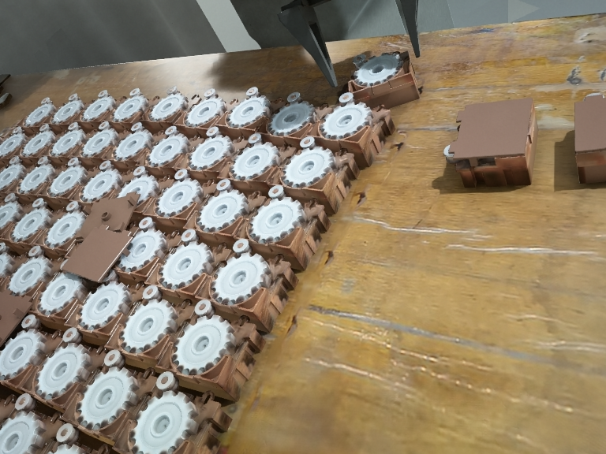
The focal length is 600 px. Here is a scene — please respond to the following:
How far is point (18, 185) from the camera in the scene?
68.4 cm

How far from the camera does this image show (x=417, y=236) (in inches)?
17.04

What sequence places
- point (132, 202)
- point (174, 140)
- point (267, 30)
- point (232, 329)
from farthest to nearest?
1. point (267, 30)
2. point (174, 140)
3. point (132, 202)
4. point (232, 329)

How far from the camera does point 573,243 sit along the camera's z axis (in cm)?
37.7

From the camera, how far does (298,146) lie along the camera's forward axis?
1.738ft

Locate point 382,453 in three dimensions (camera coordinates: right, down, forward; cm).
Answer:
(4.5, 12.9, 34.1)

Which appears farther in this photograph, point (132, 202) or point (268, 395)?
point (132, 202)

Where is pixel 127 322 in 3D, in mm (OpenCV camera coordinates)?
(-134, 73, 457)

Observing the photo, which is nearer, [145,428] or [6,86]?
[145,428]

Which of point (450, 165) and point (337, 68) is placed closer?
point (450, 165)

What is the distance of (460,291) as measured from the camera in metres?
0.388

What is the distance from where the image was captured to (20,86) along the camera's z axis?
981mm

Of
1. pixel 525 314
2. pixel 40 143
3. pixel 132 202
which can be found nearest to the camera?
pixel 525 314

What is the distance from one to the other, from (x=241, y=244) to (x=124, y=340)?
11.2 cm

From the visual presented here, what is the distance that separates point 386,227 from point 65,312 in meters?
0.277

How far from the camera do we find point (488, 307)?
0.373 meters

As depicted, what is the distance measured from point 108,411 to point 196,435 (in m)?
0.074

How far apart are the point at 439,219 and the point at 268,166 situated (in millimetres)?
157

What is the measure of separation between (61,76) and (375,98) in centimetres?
60.9

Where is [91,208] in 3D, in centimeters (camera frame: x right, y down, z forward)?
(-20.6, -1.8, 58.0)

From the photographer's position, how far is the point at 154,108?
26.32 inches

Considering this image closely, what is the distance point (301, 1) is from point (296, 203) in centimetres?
18.0

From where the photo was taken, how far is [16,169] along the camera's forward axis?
712 mm
